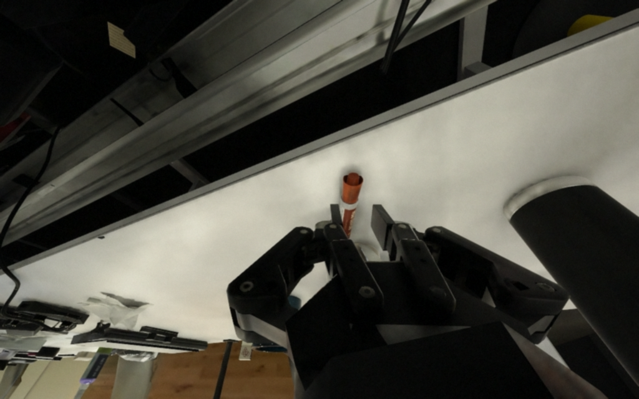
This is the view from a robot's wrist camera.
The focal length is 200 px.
depth to the spot at (361, 150): 17 cm
the power adapter cable seen at (27, 192) distance from lens: 37 cm
the spot at (416, 164) depth value: 18 cm
the spot at (628, 43) camera range: 12 cm
estimated 3D distance, the spot at (100, 312) to the power adapter cable seen at (27, 192): 33 cm
nearest pick (the spot at (188, 270), the spot at (572, 161)): the spot at (572, 161)
the spot at (268, 194) depth from viewpoint: 21 cm
distance from camera to the spot at (100, 312): 51 cm
